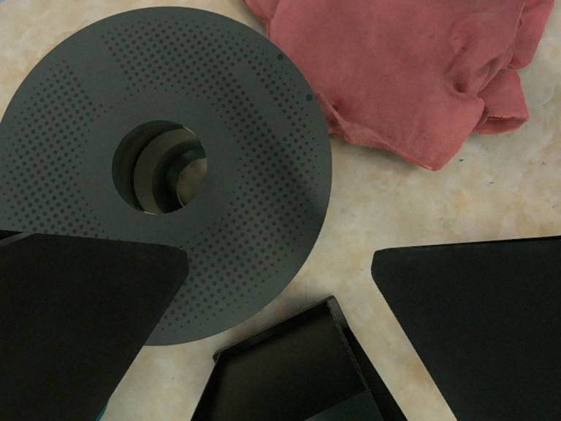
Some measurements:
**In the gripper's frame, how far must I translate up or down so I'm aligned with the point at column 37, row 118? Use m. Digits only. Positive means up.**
0.050

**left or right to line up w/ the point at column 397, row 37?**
right

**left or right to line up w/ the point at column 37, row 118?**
left

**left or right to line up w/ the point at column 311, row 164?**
right

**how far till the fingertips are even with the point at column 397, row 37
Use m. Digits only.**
0.128

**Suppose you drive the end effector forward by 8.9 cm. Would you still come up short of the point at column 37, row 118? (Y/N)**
N

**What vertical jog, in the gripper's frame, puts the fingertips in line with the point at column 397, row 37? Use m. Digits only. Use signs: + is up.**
0.109

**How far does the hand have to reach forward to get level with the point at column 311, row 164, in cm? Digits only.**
3.8

